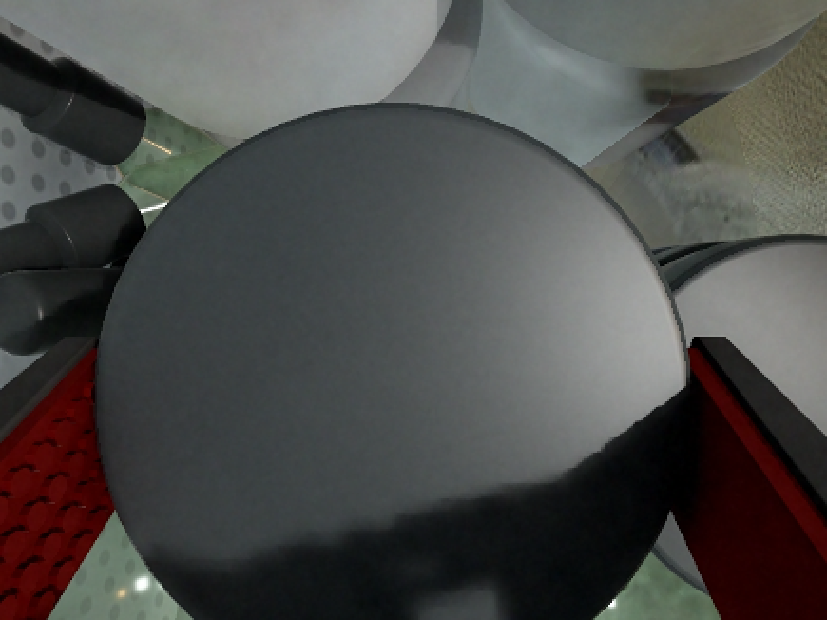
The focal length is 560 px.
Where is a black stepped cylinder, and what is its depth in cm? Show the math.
Position in the image: (90, 103)
Edge pixels: (23, 127), (61, 57)
Span in the image = √((61 − 23)² + (127 − 57)²) = 80 px
Actual span ≈ 2.0 cm
Depth = focal length × actual span ÷ span in the image = 560 × 2.0 ÷ 80 = 14.0 cm
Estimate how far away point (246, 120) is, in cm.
13.2
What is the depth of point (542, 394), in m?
0.072
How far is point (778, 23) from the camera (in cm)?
11.7
